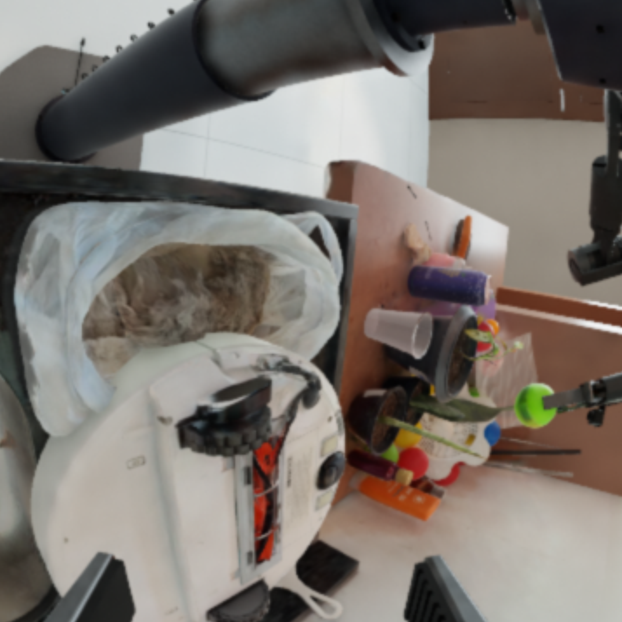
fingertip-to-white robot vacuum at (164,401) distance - 7.7 inches
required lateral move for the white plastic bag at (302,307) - Right
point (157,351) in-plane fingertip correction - Left 3.7 inches, up 0.7 inches
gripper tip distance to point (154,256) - 11.2 inches
